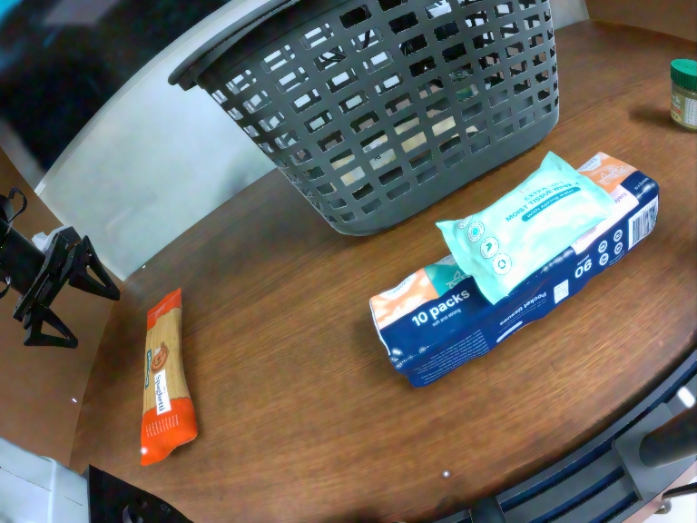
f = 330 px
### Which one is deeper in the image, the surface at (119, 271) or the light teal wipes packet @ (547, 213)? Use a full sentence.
Between the light teal wipes packet @ (547, 213) and the surface at (119, 271), the more distant from the lens is the surface at (119, 271).

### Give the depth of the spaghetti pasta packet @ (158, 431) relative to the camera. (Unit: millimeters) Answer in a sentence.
The distance from the camera to the spaghetti pasta packet @ (158, 431) comes out to 312 mm.

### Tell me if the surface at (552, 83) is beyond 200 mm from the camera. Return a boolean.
True

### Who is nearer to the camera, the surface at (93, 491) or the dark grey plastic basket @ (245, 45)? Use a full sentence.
In the comparison between the surface at (93, 491) and the dark grey plastic basket @ (245, 45), the closer to the camera is the surface at (93, 491).

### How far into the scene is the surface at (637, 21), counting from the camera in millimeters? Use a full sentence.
The image puts the surface at (637, 21) at a depth of 465 mm.

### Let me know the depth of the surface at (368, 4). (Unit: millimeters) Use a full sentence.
Relative to the camera, the surface at (368, 4) sits at a depth of 213 mm.

